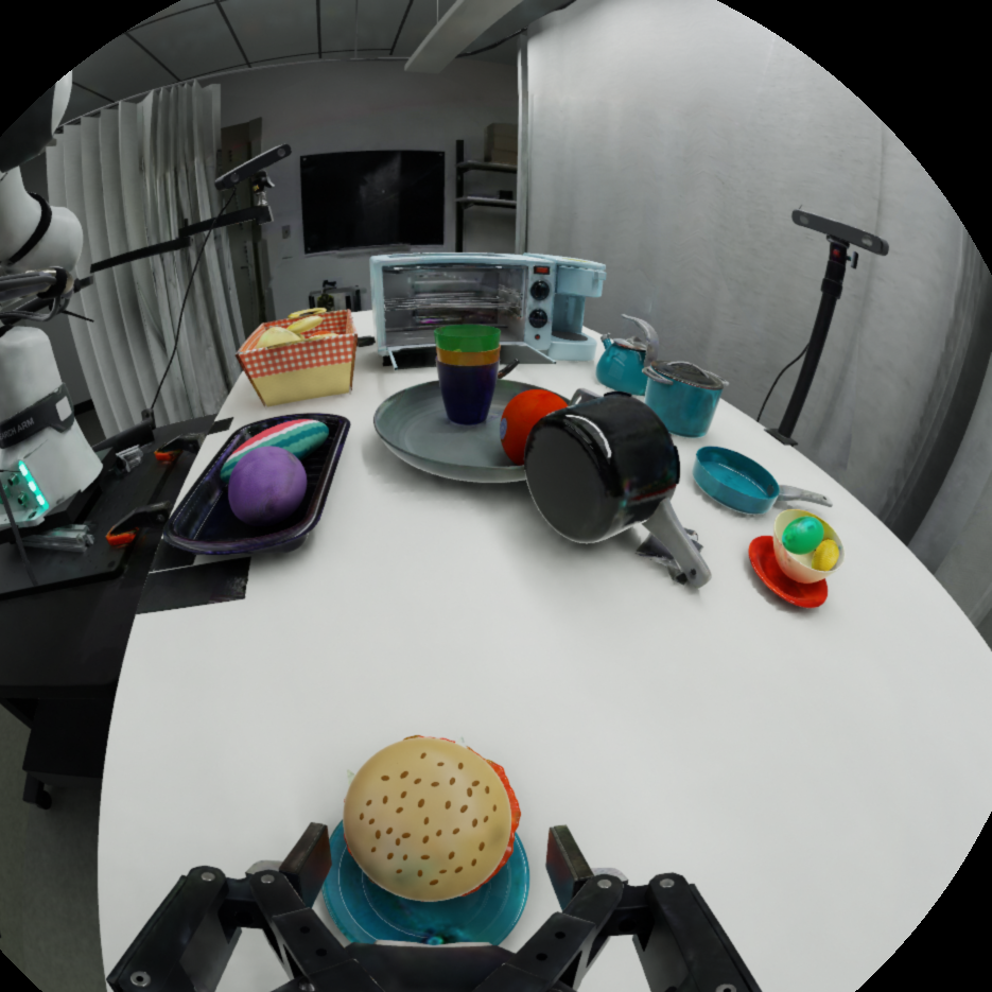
How far left or right of the fingertips is the green cup located at column 468, row 338?
A: left by 25 mm
B: right by 25 mm
=> B
Would you say point column 554, row 725 is left or right of the gripper?
A: left
B: right
=> B
The black pot located at column 606, row 453 is on the left or the right of the end effector?
A: right
B: left
=> A
What is the lateral distance, with direction, from the gripper tips to point column 330, row 453?
A: right by 115 mm
B: left by 115 mm
=> B
What is the Euclidean distance from the gripper fingertips to point column 619, row 440?
A: 398 mm
B: 263 mm
=> B
What forward distance along the gripper's pointing direction separates the fingertips from the black pot located at column 606, row 453?
A: 218 mm
B: 102 mm
=> B
Tell me how much farther the gripper must advance to line up with the green cup located at column 468, row 338.
A: 228 mm
B: 47 mm
C: 104 mm
=> A
